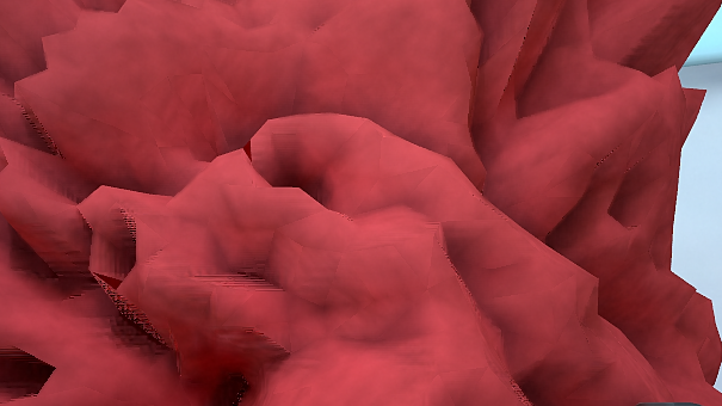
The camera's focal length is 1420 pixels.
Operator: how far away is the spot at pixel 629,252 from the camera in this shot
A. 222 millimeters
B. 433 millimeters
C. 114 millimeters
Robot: C.
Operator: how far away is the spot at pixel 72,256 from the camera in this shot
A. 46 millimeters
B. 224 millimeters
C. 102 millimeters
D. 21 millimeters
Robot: C.
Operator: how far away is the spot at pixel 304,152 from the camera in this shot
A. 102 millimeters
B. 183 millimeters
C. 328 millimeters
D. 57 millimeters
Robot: A.
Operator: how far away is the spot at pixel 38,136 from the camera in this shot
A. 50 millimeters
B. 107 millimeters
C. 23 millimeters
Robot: B.
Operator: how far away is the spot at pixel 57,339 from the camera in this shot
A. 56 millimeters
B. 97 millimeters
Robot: B.
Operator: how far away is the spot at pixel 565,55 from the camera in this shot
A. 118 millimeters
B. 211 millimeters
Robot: A.
